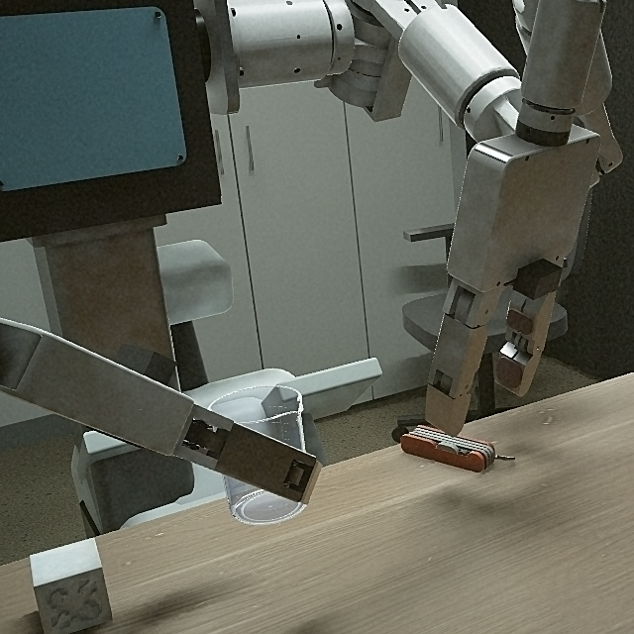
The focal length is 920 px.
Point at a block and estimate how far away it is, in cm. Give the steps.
Position in the image: (57, 587)
Opposite edges: (59, 546), (80, 630)
Apparent size = √((80 - 59)² + (630 - 546)²) = 87 px
Real size ≈ 7.2 cm
Depth = focal length × real size / apparent size = 920 × 7.2 / 87 = 76.1 cm
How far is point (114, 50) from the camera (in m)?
0.999
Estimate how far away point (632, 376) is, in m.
1.173
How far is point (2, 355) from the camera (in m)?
0.522
